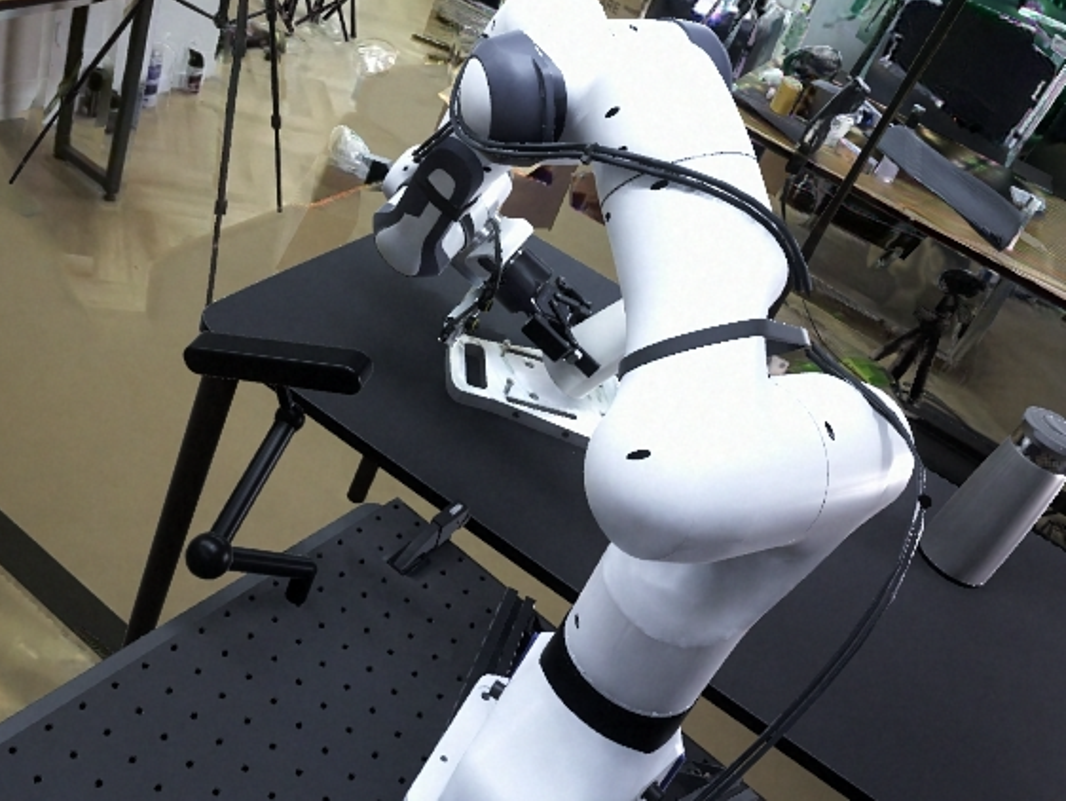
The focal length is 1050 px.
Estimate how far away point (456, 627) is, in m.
1.000
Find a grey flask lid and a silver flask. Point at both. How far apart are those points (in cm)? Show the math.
Grey flask lid: at (1051, 431), depth ≈ 124.2 cm
Silver flask: at (1017, 503), depth ≈ 127.5 cm
Difference across the image ≈ 9.3 cm
Depth difference = 127.5 - 124.2 = 3.3 cm
Distance = √(difference across the image² + depth difference²) = √(9.3² + 3.3²) = 9.9 cm
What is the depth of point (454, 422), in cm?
125.9
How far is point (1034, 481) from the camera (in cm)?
125.9
